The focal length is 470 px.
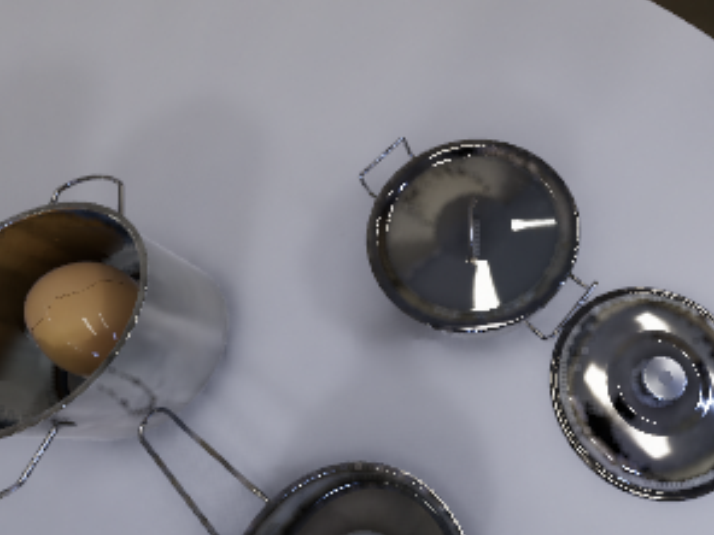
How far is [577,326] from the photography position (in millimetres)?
210

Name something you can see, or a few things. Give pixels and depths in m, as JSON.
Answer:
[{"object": "silver lid", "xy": [633, 362], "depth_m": 0.189}]

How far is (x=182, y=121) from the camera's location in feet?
1.136

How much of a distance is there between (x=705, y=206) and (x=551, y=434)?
0.148 meters

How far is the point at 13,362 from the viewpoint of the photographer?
27.7cm

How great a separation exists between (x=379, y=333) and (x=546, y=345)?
0.084m

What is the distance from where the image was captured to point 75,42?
0.410 m

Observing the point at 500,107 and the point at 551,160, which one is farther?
the point at 500,107

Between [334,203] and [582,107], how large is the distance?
0.536ft

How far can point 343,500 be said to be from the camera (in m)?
0.225

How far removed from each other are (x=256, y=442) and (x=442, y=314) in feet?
0.364

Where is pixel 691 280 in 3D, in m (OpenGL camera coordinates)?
(0.172, -0.007, -0.201)

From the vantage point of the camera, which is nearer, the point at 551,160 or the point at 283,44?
the point at 551,160

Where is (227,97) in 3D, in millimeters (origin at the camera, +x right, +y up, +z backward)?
(-76, 118, -344)

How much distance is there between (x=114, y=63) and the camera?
388 mm

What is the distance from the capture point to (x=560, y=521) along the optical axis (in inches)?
7.52

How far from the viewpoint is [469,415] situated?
21.9 cm
